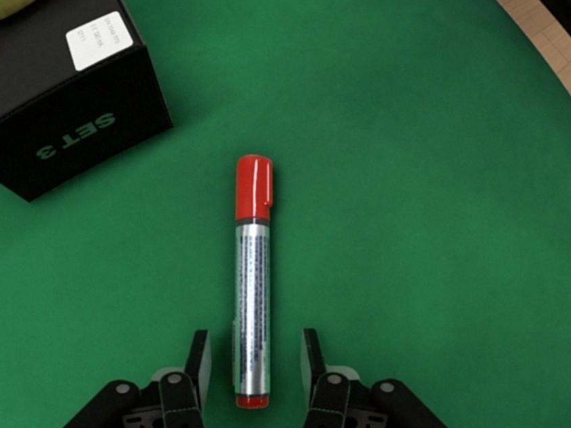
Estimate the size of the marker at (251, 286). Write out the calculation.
Physical size ≈ 12.6 cm
Endpoints: (250, 408), (254, 154)
Size in pixels = √((254 - 250)² + (408 - 154)²) = 254 px
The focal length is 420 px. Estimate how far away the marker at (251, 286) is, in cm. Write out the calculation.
Distance from the camera = focal length × physical size / size in pixels = 420 × 12.6 / 254 = 20.8 cm
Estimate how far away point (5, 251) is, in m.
0.22
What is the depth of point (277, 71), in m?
0.24
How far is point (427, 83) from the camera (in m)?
0.24
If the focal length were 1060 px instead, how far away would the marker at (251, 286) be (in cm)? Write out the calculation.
Distance from the camera = focal length × physical size / size in pixels = 1060 × 12.6 / 254 = 52.6 cm
